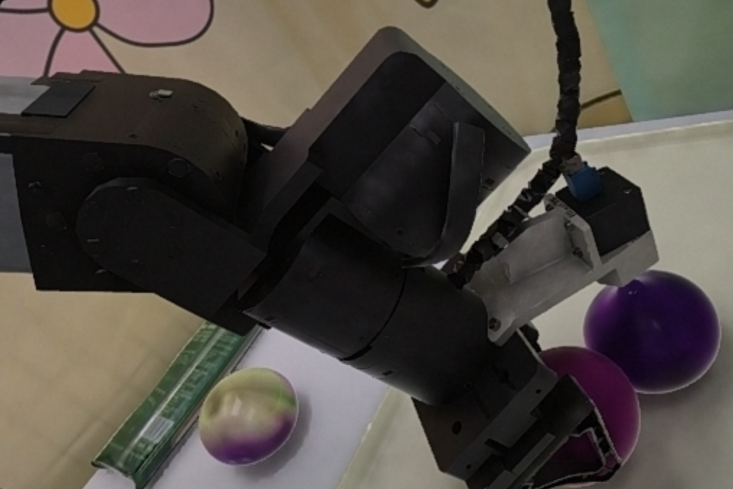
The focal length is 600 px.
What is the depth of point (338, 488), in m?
0.409
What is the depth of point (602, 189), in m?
0.271
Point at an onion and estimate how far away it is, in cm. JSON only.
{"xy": [238, 410], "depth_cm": 46.3}
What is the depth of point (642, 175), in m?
0.510
